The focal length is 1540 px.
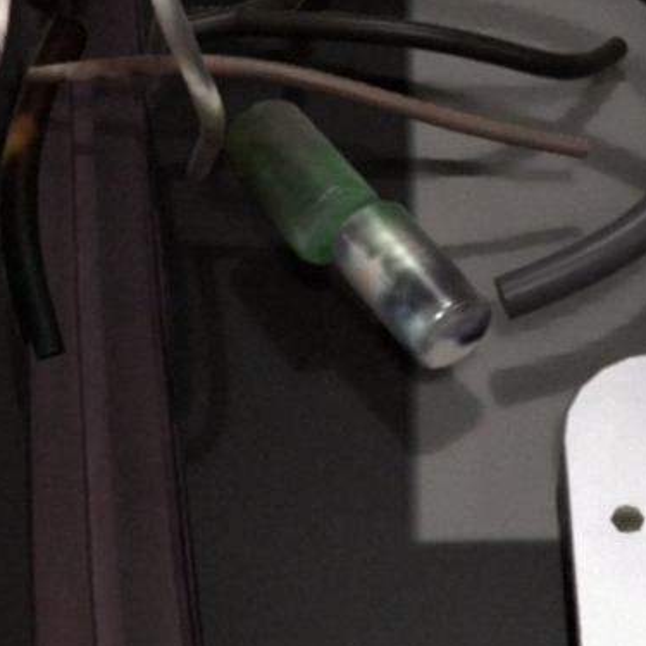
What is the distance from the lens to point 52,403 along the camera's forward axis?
0.909ft

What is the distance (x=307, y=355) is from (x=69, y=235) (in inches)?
2.12

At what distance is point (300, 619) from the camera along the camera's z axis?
0.275 meters

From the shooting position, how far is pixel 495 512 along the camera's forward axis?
0.286 metres

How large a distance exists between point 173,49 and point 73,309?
6.1 cm

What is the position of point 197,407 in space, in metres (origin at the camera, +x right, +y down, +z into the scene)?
(-0.025, 0.017, 0.307)

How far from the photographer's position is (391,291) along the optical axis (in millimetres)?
286

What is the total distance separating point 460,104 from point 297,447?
0.336ft

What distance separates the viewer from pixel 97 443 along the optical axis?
0.908ft

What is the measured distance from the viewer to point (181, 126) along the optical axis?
0.362 meters

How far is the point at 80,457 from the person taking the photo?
0.882 feet

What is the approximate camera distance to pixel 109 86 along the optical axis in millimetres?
332

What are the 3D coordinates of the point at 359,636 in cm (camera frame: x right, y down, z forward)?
(0.6, 5.6, 27.1)

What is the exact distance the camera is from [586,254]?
289 millimetres

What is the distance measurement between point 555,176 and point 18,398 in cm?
12.6

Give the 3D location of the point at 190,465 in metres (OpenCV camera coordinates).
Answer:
(-0.026, 0.028, 0.298)
